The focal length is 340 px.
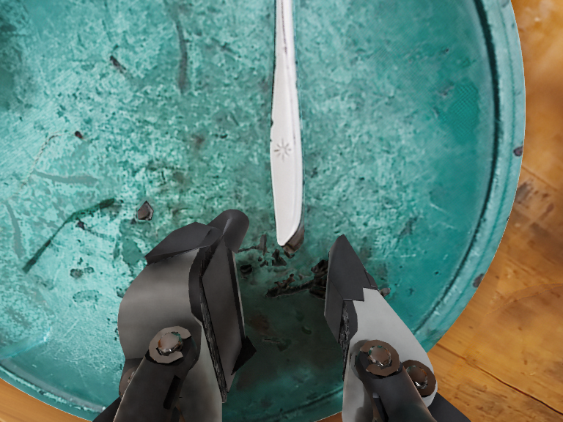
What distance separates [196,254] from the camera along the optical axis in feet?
0.288

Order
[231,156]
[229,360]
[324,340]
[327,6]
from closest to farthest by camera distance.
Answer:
[229,360]
[327,6]
[231,156]
[324,340]

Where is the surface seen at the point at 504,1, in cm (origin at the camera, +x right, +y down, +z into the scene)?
(8.4, -7.9, 12.8)

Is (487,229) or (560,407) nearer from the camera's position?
(487,229)

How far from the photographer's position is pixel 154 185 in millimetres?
160

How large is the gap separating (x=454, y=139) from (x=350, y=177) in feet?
0.155

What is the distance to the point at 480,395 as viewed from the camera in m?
0.202

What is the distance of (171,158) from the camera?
0.156 meters

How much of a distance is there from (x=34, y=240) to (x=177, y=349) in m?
0.141

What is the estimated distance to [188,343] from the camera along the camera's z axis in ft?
0.242

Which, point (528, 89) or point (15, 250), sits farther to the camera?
point (15, 250)

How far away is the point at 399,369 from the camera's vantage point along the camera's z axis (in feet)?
0.247

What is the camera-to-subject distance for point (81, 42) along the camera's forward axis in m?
0.142

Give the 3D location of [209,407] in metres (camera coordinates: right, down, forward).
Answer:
(-0.018, 0.050, 0.087)

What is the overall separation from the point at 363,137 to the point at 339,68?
0.030 metres

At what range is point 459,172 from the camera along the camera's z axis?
15.2 centimetres

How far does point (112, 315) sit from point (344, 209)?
13.4 centimetres
